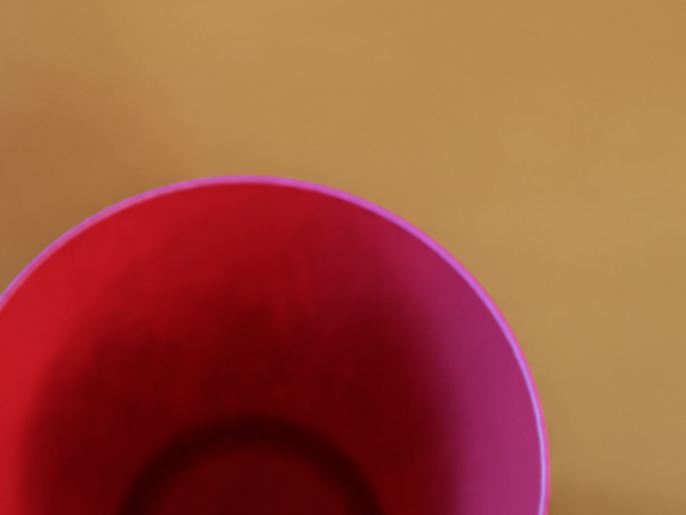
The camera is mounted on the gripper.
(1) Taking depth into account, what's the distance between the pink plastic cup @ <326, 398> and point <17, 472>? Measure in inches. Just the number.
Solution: 2.6
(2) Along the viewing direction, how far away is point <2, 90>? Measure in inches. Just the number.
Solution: 10.0
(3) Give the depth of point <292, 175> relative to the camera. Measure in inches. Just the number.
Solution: 9.8
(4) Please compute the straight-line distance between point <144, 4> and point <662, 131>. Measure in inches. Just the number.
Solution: 5.2
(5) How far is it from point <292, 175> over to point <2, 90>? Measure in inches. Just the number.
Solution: 2.9
